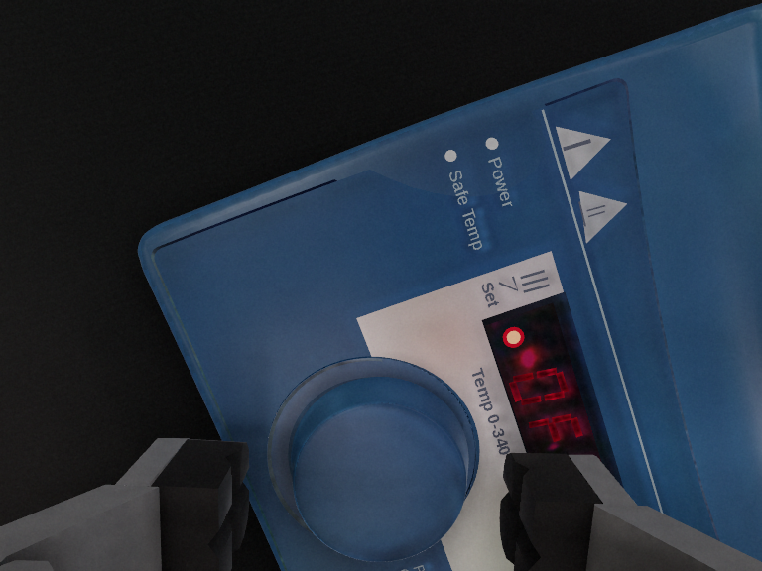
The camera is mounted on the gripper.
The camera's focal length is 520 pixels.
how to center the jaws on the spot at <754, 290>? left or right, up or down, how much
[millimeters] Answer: The alignment correction needed for the spot at <754, 290> in the tool frame is 71 millimeters to the right and 32 millimeters up.
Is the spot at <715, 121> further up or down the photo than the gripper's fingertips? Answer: In the photo, the spot at <715, 121> appears further up.
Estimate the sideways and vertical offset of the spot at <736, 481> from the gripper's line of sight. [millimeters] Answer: You point straight at the spot at <736, 481> after moving 74 millimeters to the right and 8 millimeters down.
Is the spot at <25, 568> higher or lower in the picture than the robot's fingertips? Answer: In the picture, the spot at <25, 568> appears lower than the robot's fingertips.
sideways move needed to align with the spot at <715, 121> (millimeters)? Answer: Compared with the fingertips, the spot at <715, 121> sits off to the side by 61 millimeters to the right.
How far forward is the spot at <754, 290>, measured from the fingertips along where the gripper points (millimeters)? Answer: The approach-axis offset between the TCP and the spot at <754, 290> is 10 millimeters.
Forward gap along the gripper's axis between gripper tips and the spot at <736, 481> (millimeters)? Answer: The fingertips would draw even with the spot at <736, 481> after a forward move of 13 millimeters.
